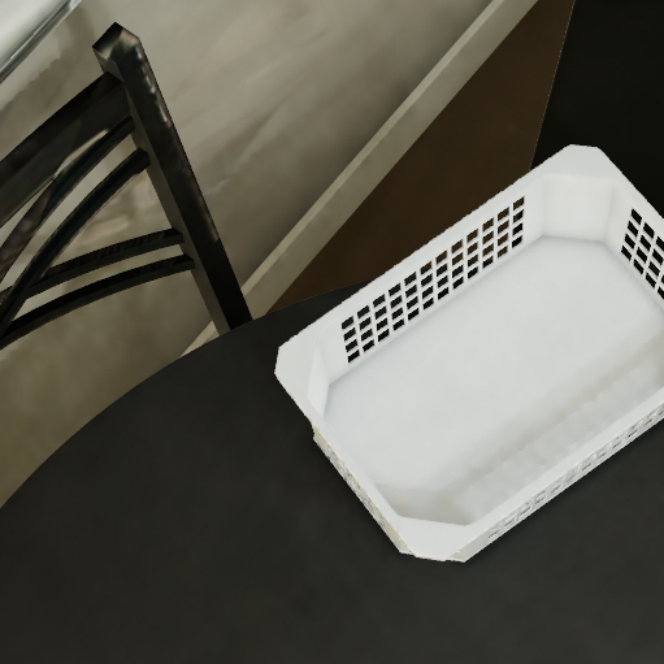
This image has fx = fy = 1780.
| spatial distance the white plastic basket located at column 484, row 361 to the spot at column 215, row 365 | 0.20 meters. |
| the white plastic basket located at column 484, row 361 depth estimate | 1.35 meters. |
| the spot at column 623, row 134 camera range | 1.76 meters. |
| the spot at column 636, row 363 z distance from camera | 1.34 meters. |
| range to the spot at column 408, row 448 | 1.32 meters. |
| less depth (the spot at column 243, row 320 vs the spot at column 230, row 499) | The spot at column 230, row 499. |
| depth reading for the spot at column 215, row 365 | 1.36 meters. |
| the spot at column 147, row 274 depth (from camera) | 1.55 meters. |
